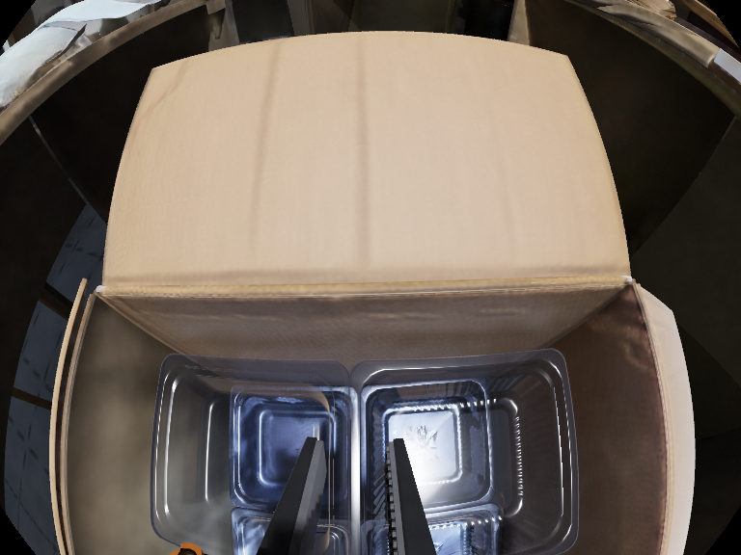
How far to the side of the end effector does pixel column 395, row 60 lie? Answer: Just about 1.7 centimeters to the right.
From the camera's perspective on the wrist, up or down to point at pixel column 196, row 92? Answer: Shift up, then it points at pixel column 196, row 92.
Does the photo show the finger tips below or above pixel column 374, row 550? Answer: In the photo, the finger tips are above pixel column 374, row 550.
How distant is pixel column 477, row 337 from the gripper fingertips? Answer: 7.9 centimeters from the fingertips.
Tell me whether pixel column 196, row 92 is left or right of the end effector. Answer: Left.
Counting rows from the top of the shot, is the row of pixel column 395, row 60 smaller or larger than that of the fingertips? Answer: The row number is smaller for pixel column 395, row 60.
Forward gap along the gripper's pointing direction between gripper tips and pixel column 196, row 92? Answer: 1.2 centimeters ahead.
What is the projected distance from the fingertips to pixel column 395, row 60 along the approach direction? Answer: 1.5 centimeters in the pointing direction.
